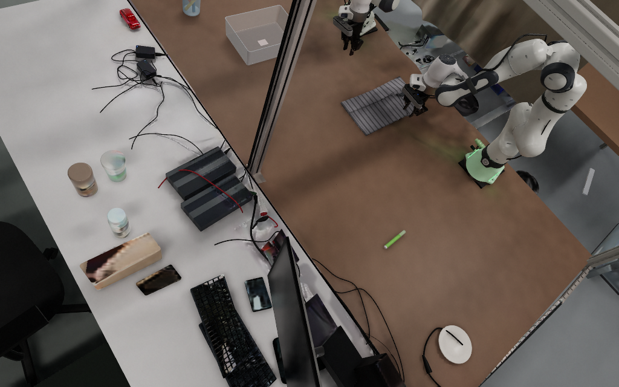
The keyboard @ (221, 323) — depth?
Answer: 1.4 m
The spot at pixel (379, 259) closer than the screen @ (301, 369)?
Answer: Nope
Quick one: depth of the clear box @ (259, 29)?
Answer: 2.1 m
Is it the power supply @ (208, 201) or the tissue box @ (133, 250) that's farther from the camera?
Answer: The power supply
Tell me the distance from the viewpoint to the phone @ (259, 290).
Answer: 1.5 m
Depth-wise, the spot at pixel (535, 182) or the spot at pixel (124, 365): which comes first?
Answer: The spot at pixel (124, 365)
